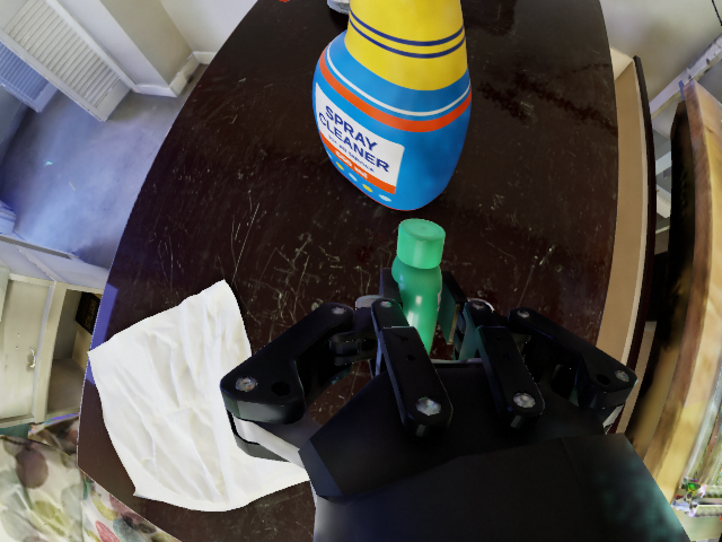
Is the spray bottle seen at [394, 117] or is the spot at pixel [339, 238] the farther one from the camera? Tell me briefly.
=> My answer is the spot at pixel [339, 238].
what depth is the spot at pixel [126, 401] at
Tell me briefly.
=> Close to 26.2 centimetres.
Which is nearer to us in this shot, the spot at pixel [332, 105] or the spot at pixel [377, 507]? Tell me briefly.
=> The closer one is the spot at pixel [377, 507].
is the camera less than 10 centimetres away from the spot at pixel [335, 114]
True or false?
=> false
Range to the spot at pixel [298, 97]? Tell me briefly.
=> Depth: 30.1 centimetres.
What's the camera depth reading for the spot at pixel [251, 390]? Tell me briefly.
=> Estimated at 8.0 centimetres.
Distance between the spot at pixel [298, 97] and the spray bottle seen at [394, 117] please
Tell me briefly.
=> ~19.3 centimetres
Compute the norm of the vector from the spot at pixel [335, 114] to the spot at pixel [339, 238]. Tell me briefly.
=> Roughly 11.3 centimetres.
